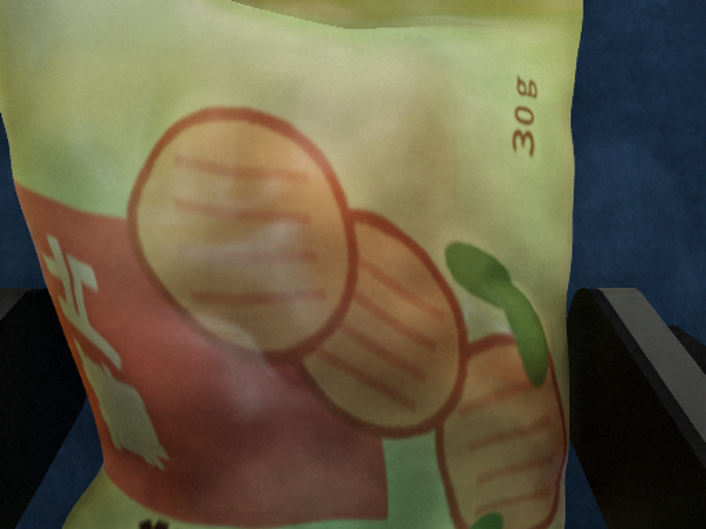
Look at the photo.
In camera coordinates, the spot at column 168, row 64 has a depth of 2.5 inches.
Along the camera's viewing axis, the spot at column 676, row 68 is 5.3 inches out.
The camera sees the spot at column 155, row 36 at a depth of 2.6 inches.
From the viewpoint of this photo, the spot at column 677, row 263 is 5.2 inches away.
